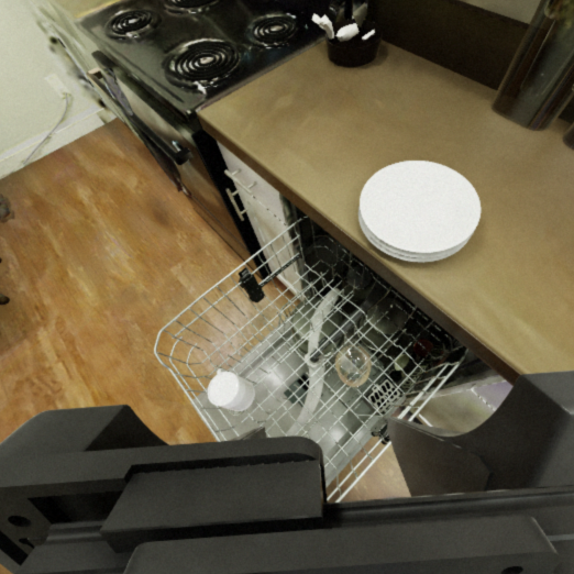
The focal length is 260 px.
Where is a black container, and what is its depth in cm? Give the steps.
Position in the image: (354, 43)
Endpoints: (325, 43), (382, 29)
Span in the image = sqrt((382 - 325)^2 + (43 - 29)^2) = 59 px
True span ≈ 15.9 cm
Distance = focal length * true span / span in the image = 260 * 15.9 / 59 = 70.1 cm
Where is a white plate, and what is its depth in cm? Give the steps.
Position in the image: (429, 212)
Endpoints: (359, 206), (480, 206)
Span in the image = 480 - 359 = 121 px
True span ≈ 20.3 cm
Distance = focal length * true span / span in the image = 260 * 20.3 / 121 = 43.6 cm
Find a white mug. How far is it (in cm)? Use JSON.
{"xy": [232, 390], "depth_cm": 59.7}
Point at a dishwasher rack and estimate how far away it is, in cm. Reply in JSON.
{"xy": [249, 283], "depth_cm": 69.8}
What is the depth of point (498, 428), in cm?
6.2
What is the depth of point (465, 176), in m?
0.532
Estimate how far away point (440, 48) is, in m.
0.662
